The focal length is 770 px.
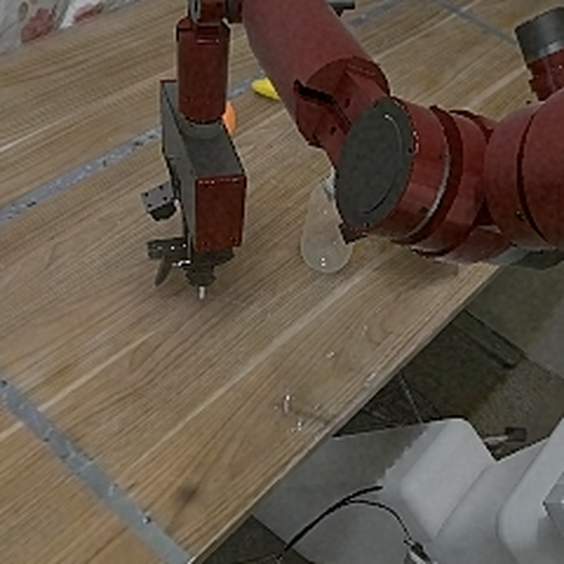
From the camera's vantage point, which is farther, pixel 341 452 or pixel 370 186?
pixel 341 452

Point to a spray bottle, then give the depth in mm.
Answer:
(323, 243), 885 mm

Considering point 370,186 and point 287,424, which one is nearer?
point 370,186

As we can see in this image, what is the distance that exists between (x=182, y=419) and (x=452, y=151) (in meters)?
0.45

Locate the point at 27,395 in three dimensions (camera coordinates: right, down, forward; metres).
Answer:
(-0.250, 0.114, 0.773)

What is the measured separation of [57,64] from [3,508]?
2.272 feet

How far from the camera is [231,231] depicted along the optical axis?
71.5 cm

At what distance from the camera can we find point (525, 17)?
1.42m

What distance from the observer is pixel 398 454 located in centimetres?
130.1

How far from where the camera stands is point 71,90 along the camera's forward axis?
44.02 inches

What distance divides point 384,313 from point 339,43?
453mm

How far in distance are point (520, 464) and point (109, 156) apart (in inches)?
28.95

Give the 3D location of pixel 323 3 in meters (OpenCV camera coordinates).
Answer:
(0.029, -0.187, 0.540)

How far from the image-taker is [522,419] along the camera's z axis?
1869 mm

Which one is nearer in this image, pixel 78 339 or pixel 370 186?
pixel 370 186

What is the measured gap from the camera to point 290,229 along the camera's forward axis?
3.201 feet

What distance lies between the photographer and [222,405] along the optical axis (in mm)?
787

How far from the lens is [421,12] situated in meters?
1.39
